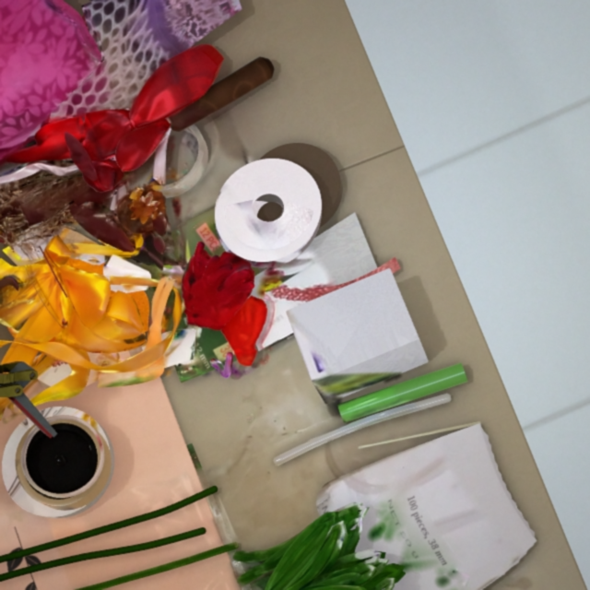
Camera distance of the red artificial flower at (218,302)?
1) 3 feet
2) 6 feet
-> 2) 6 feet
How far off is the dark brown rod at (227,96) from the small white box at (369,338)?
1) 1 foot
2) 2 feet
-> 1) 1 foot
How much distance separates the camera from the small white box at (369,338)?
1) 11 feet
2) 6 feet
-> 2) 6 feet
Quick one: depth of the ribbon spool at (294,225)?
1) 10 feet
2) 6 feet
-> 2) 6 feet
